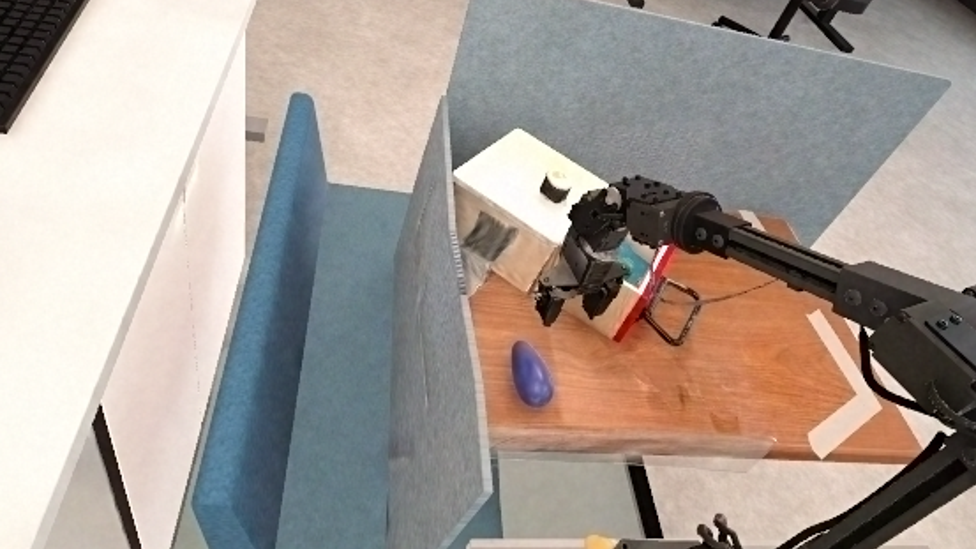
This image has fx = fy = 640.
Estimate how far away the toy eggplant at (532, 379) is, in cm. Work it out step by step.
True size ≈ 7.4 cm
Opposite edges: (519, 340), (541, 406)
Size in the image = √((541 − 519)² + (406 − 340)²) = 70 px
Distance = focal length × true size / size in the image = 640 × 7.4 / 70 = 67.7 cm
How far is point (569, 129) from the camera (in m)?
0.88
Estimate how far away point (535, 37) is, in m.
0.78
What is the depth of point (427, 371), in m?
0.65
